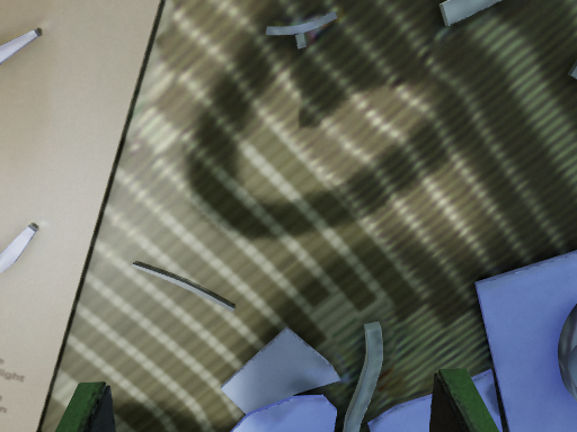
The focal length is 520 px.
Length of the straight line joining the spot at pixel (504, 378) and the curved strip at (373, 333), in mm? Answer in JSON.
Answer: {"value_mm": 89}
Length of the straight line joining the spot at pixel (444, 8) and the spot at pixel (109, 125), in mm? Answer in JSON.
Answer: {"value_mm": 170}
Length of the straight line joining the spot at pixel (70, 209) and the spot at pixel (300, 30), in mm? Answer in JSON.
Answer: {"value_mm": 149}
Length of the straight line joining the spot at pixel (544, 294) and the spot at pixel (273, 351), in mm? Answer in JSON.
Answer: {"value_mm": 160}
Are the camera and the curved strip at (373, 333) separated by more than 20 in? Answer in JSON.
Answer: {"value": false}
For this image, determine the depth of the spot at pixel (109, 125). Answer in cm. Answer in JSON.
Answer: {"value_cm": 26}
